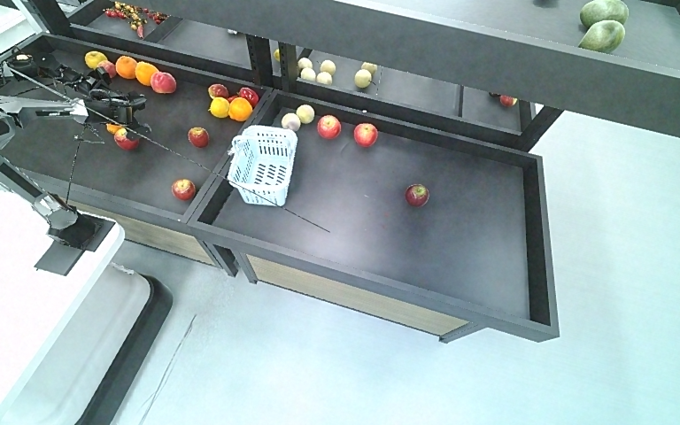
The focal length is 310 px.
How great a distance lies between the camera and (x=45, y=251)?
88.4cm

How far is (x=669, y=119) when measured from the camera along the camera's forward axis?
0.551 m

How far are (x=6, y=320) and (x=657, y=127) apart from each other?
153.5 centimetres

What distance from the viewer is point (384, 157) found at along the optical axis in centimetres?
131.5

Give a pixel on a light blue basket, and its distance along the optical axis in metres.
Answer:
(282, 187), 1.016 metres

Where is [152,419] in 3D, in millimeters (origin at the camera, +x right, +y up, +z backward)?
(-829, -916, -1358)

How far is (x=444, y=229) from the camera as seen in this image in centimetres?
114.5

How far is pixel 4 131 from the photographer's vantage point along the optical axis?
0.607 meters

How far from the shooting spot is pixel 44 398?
1015 millimetres

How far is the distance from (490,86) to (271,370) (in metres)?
1.488

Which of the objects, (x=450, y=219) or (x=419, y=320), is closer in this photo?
(x=450, y=219)

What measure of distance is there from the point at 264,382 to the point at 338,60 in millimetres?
1665

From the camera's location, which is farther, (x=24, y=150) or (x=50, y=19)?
(x=50, y=19)

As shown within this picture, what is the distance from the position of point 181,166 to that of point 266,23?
78.9cm

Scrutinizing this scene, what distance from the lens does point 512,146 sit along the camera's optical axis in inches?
54.70

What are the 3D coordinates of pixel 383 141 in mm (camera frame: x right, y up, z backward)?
(195, 317, -1365)

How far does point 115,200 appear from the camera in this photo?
3.381 feet

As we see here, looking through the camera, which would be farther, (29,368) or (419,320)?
(419,320)
